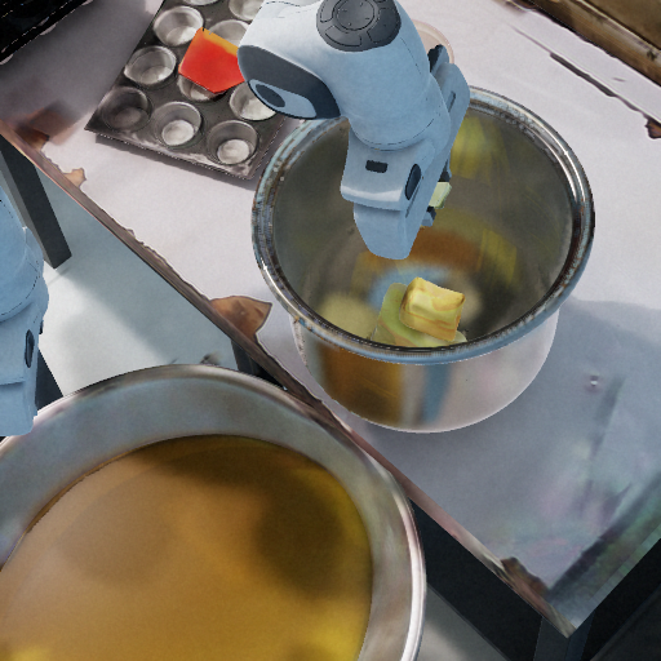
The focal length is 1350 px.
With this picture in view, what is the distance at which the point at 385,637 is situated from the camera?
1.534m

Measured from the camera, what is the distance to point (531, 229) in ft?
5.105

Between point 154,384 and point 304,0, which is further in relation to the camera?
point 154,384

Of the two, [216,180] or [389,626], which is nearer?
[389,626]

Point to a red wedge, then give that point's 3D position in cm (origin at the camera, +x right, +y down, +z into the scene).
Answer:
[217, 76], at (-15.6, -35.0, 185.8)

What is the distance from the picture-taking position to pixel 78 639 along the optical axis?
1.616m

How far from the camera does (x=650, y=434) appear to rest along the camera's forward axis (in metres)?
1.566

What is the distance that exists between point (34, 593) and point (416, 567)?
1.574 ft

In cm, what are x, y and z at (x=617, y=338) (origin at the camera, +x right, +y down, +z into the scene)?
(34.8, 1.0, 163.3)

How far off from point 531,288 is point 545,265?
1.93 inches

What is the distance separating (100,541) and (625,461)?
0.649 metres

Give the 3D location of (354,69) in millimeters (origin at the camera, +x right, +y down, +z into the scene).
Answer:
(20, -220, 1134)

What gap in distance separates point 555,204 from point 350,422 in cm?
36.0

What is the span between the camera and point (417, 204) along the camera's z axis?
1.296 meters

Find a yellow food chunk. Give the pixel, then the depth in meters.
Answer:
[424,310], 1.542 meters

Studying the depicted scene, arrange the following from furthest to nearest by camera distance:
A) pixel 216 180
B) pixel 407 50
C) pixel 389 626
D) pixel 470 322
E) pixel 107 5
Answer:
1. pixel 107 5
2. pixel 216 180
3. pixel 470 322
4. pixel 389 626
5. pixel 407 50

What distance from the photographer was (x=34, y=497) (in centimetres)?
169.4

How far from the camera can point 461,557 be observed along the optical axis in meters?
2.042

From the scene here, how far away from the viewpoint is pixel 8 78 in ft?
6.285
